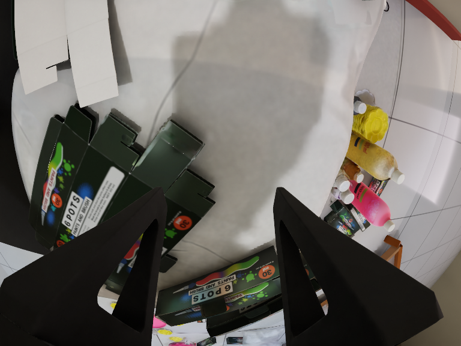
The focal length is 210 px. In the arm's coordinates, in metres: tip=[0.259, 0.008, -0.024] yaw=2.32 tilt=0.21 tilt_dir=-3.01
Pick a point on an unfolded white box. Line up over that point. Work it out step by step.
Unfolded white box: pixel (95, 75)
Where the gripper would land: (212, 145)
Offset right in the picture ≈ -0.076 m
Offset up in the picture ≈ 0.061 m
Picture right, in the arm's axes = (cos(yaw), sin(yaw)) = (cos(2.32), sin(2.32)) = (-0.681, 0.732)
Picture up, in the arm's axes = (-sin(yaw), cos(yaw)) = (-0.732, -0.681)
Move = offset right × picture right + offset up × picture up = -0.076 × (-0.681, 0.732) + 0.061 × (-0.732, -0.681) = (0.007, -0.097) m
Target = tip + move = (0.259, 0.008) + (0.007, -0.097) = (0.266, -0.089) m
Distance to move = √(0.007² + (-0.097)²) = 0.097 m
Lined up already (within 0.02 m)? 0.097 ≥ 0.02, so no
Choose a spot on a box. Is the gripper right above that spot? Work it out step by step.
Box: pixel (214, 290)
Where the gripper would land: (212, 145)
Offset right in the picture ≈ -0.006 m
Offset up in the picture ≈ -0.149 m
Picture right, in the arm's axes = (cos(yaw), sin(yaw)) = (cos(2.32), sin(2.32)) = (-0.681, 0.732)
Picture up, in the arm's axes = (-sin(yaw), cos(yaw)) = (-0.732, -0.681)
Move = offset right × picture right + offset up × picture up = -0.006 × (-0.681, 0.732) + (-0.149) × (-0.732, -0.681) = (0.113, 0.097) m
Target = tip + move = (0.259, 0.008) + (0.113, 0.097) = (0.372, 0.105) m
Distance to move = √(0.113² + 0.097²) = 0.149 m
Lined up (within 0.02 m)? 0.149 ≥ 0.02, so no
